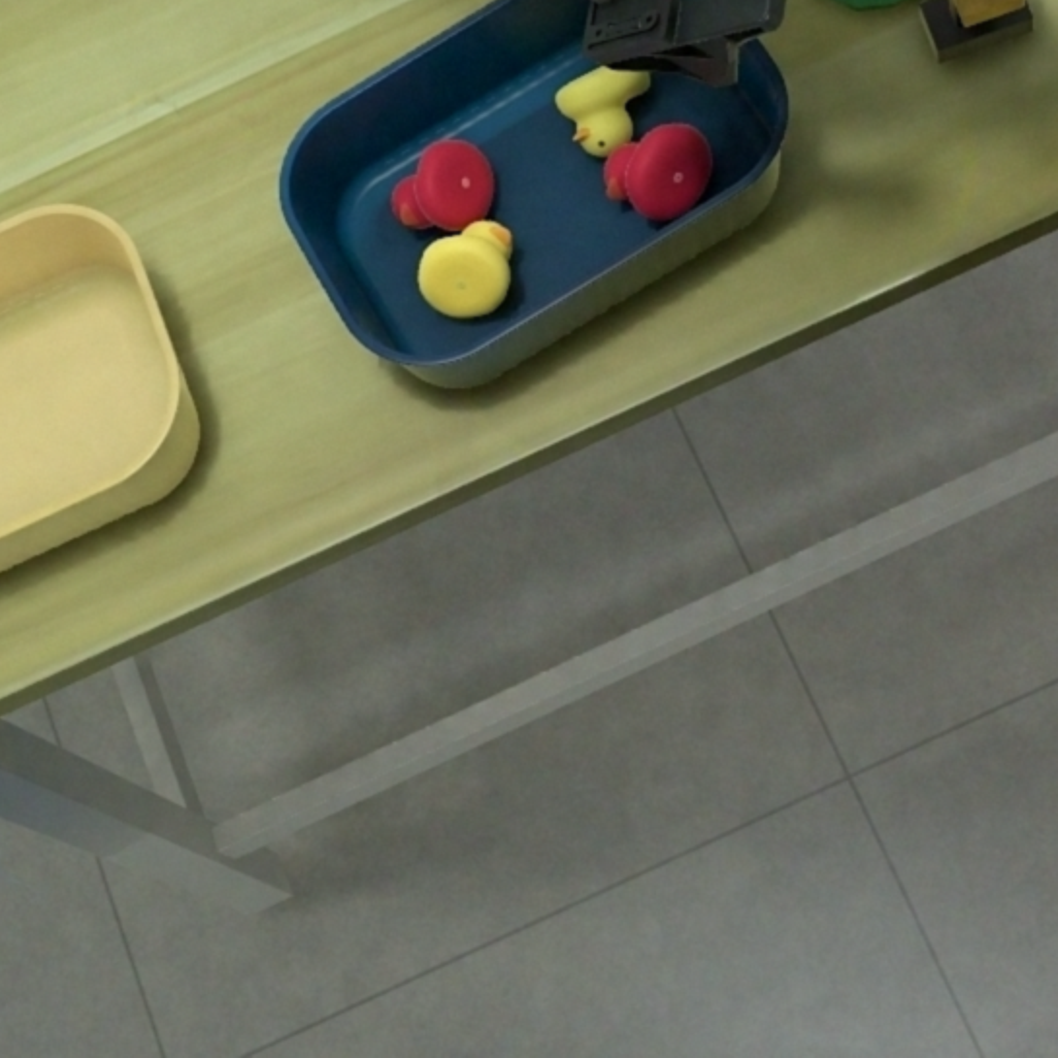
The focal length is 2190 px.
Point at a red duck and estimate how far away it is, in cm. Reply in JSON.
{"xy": [668, 177], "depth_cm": 107.2}
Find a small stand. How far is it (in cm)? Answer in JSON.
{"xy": [985, 2], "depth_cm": 103.4}
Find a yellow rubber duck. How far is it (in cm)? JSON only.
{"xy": [587, 101], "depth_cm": 108.6}
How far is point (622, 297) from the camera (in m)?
1.086
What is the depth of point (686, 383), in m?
1.074
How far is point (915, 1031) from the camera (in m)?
1.672
